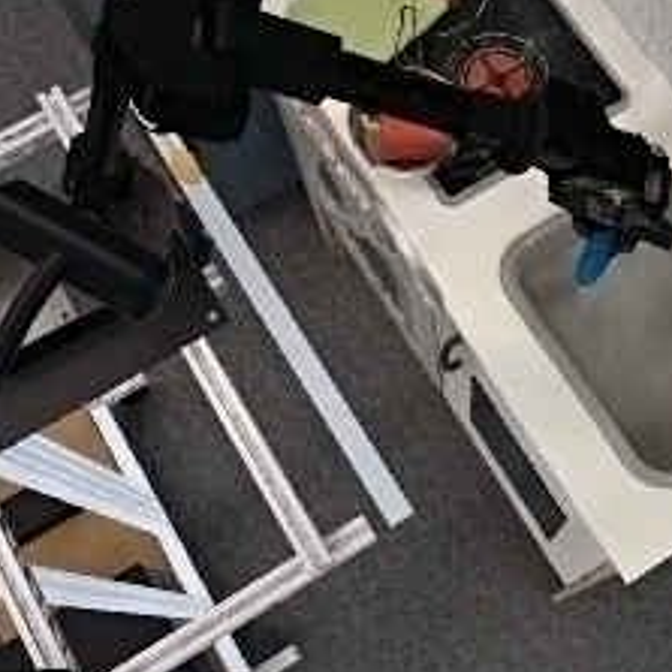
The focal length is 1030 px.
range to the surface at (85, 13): 1150 millimetres
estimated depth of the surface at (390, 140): 836 millimetres
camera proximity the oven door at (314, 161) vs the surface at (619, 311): The surface at (619, 311)
